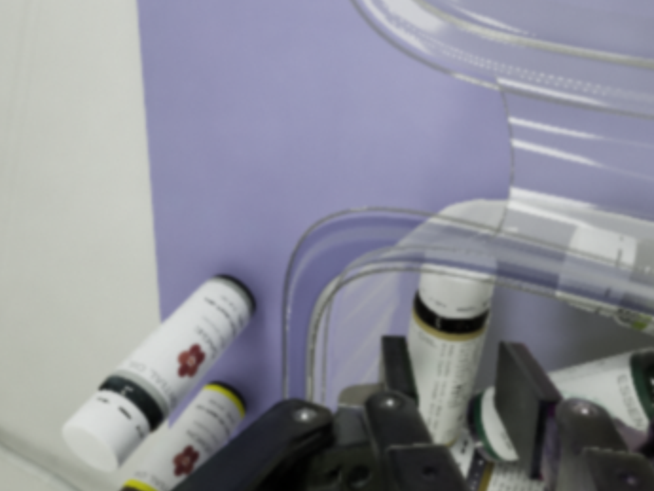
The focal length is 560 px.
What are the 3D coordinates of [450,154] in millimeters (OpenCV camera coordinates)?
(36, -26, 159)

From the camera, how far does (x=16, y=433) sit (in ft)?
1.377

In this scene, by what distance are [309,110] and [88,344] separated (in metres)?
0.206

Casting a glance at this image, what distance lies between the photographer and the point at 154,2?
0.575 feet

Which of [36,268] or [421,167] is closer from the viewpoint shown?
[421,167]

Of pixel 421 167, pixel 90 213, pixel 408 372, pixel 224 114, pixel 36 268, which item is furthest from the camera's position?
pixel 36 268

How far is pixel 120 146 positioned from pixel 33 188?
64 mm

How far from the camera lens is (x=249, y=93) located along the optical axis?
178 millimetres

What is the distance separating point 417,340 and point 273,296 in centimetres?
7.3

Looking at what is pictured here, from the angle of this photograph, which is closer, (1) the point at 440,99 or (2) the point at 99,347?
(1) the point at 440,99

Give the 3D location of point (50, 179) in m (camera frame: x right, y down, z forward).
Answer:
(-0.117, -0.029, 0.247)

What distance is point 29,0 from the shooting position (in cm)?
19.9

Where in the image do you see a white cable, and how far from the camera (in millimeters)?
(8, 457), 414 millimeters

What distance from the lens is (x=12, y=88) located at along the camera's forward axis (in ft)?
0.743

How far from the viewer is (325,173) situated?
18.2 cm

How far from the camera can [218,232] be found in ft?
0.715

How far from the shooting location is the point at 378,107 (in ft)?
0.528

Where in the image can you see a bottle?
(163,353)
